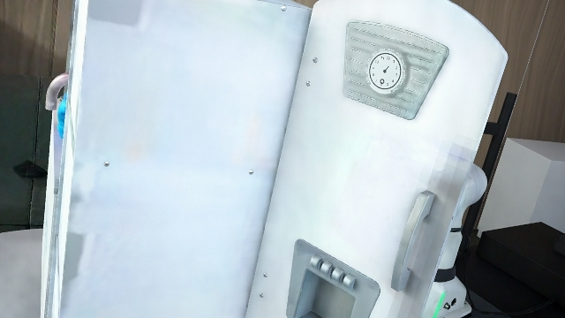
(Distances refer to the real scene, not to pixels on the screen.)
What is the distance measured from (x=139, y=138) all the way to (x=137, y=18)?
0.15 m

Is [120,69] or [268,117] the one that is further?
[268,117]

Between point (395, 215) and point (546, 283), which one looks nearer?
point (395, 215)

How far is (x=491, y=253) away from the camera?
1.99 metres

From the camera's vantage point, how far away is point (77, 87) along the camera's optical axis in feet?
2.59

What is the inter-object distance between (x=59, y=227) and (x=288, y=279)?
421 millimetres

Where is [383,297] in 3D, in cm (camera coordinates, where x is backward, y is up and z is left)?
(-72.4, -17.0, -12.4)

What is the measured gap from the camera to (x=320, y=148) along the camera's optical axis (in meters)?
0.76

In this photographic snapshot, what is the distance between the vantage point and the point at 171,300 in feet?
2.75

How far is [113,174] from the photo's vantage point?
737 mm

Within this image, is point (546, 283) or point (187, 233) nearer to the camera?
point (187, 233)

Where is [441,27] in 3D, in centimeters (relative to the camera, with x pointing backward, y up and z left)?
(-63.4, 14.1, -17.2)

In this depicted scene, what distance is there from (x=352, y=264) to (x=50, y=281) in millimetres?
575

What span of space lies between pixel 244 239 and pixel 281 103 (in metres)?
0.20

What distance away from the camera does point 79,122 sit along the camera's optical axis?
2.289 feet

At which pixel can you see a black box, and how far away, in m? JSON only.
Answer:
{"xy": [528, 250], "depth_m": 1.934}

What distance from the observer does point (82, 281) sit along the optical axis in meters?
0.78

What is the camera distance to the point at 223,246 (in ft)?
2.73
